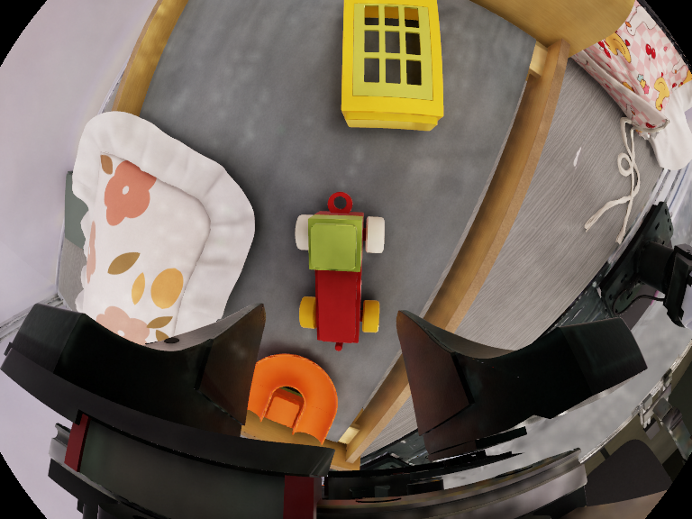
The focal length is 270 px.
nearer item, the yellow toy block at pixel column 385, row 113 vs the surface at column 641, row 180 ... The yellow toy block at pixel column 385, row 113
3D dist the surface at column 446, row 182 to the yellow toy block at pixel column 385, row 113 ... 74 millimetres
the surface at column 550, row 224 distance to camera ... 260 millimetres
